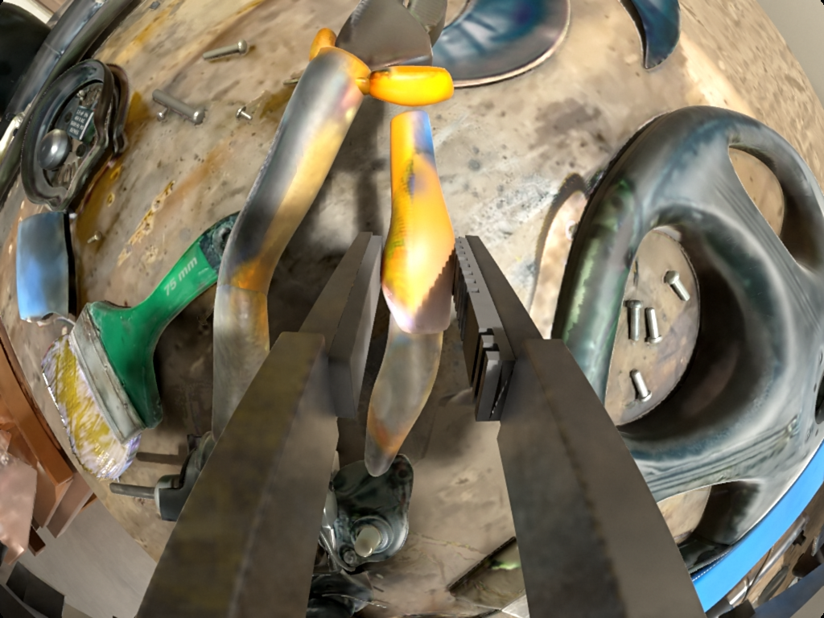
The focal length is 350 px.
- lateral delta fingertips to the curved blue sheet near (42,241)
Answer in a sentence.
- The side offset from the fingertips to the curved blue sheet near (42,241) works out to 0.279 m to the left.
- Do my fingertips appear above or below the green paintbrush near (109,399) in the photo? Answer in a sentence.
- In the photo, the fingertips are above the green paintbrush near (109,399).
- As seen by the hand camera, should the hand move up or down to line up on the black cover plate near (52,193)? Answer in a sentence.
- Going by the hand-eye camera, the hand must shift toward the black cover plate near (52,193) up.
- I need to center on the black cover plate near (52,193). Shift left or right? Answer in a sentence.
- Compared with the jaws, the black cover plate near (52,193) is off to the left.
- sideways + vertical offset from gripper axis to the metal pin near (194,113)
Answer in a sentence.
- To point right at the metal pin near (194,113), I need to shift 0.134 m to the left and 0.058 m up.
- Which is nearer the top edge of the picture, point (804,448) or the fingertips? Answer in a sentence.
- The fingertips are nearer the top of the picture than point (804,448).
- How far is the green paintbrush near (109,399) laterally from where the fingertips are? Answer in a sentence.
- Centering the tool tip on the green paintbrush near (109,399) calls for a sideways translation of 0.199 m to the left.
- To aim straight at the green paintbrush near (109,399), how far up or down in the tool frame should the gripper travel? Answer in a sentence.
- The TCP, moving up or down in the tool frame to center on the green paintbrush near (109,399), needs to go 0.098 m down.
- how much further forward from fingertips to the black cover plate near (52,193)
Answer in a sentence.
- The gripper's remaining advance to be level with the black cover plate near (52,193) is 0.090 m.
